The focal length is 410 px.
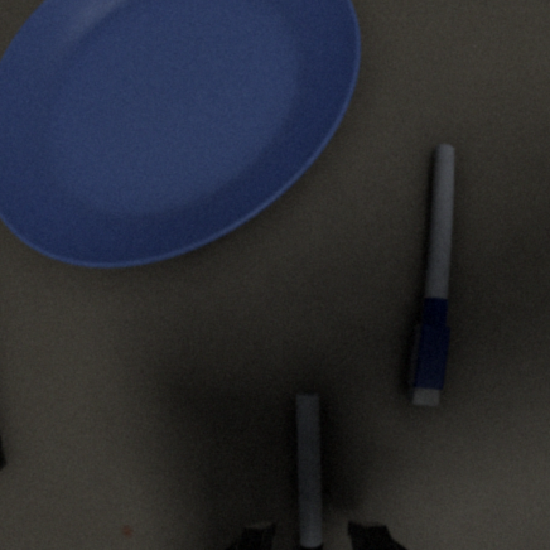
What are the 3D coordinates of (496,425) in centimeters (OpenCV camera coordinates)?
(9.1, 6.2, 14.5)

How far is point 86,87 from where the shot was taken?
185mm

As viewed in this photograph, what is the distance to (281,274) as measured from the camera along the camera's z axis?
0.537 ft

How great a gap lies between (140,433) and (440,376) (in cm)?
12.5

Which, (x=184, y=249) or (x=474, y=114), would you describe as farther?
(x=474, y=114)

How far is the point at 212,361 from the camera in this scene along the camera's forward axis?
0.163 metres

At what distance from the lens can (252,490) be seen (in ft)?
0.506

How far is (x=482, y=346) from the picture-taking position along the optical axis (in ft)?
0.493

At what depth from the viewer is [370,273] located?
6.28 inches

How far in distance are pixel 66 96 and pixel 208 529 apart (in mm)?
222

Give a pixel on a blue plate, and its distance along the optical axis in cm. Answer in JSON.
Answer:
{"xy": [101, 90], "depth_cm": 18.3}

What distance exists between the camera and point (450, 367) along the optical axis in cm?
15.1

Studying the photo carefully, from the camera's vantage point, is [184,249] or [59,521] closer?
[184,249]

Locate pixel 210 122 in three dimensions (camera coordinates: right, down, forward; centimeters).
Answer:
(-2.9, -6.7, 17.2)

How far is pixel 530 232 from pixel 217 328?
139mm

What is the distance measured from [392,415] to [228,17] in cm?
20.1

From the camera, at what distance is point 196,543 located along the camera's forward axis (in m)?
0.154
